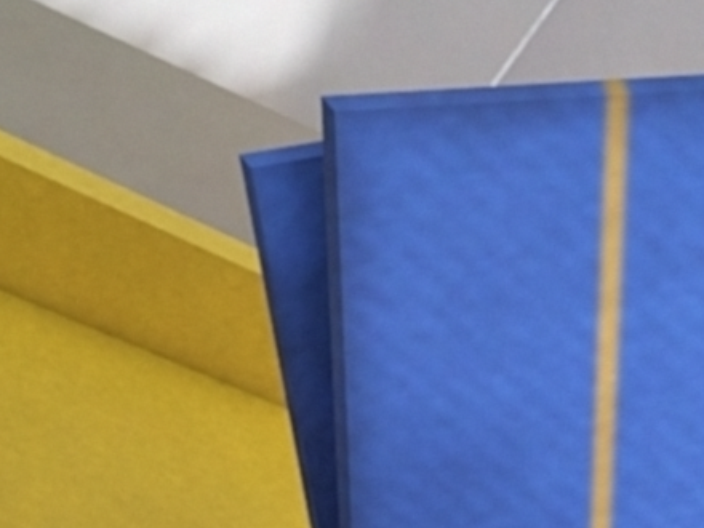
The depth of pixel (354, 293) is 153 millimetres.
In this photo, of pixel (168, 133) and pixel (388, 300), the more distant one is pixel (168, 133).
The estimated depth of pixel (466, 330) from the camera is 156 millimetres.
The depth of pixel (679, 304) is 158 millimetres.
The camera's distance to pixel (672, 304) comes out to 157 millimetres.
Looking through the camera, pixel (586, 98) is about 149 millimetres away.
